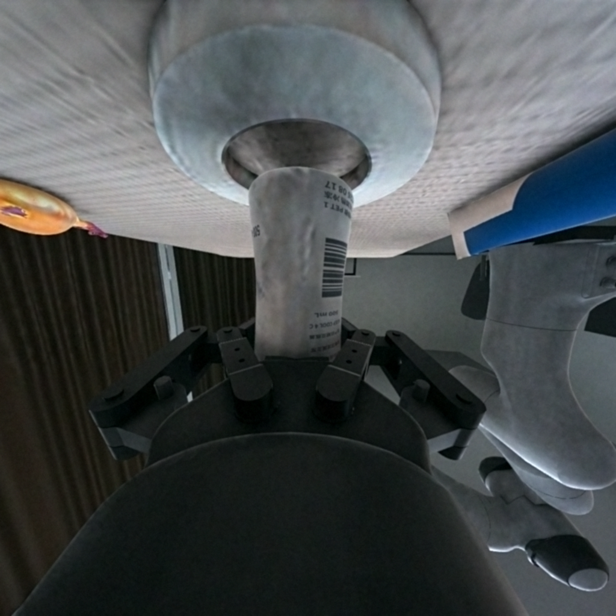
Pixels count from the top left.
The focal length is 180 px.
Input: What distance is the white bottle at (299, 266) from the camera at in millimeters? Say it as you would aloud.
Output: eighty-six millimetres
Input: The orange rubber chicken toy at (20, 214) vs the surface at (342, 110): how much deeper into the scene is the first in millimeters? Say it as you would aloud.
Output: eighty millimetres
Input: Roughly how far is the orange rubber chicken toy at (20, 214) from the white bottle at (299, 266) in the actual scene in millimeters? Say it as you would aloud.
Output: two hundred thirty-nine millimetres
Input: Distance of the surface at (341, 341) from camera < 200 millimetres? Return a boolean.
Output: true
Input: If I'm looking through this camera, how far away is the surface at (101, 354) in millimeters? Say it as you would aloud.
Output: five hundred thirty-two millimetres
Input: If I drew a straight line from the surface at (350, 357) to the surface at (341, 341), how long would it be in millimeters? Say it as you would aloud.
Output: forty-six millimetres
Input: Estimate depth: the surface at (457, 457). I need it in millimeters. Say it as you would aloud.
Output: sixty-seven millimetres
Input: Depth of the surface at (542, 57) from the viewer in millimeters? Say it as you would aloud.
Output: fifty-eight millimetres
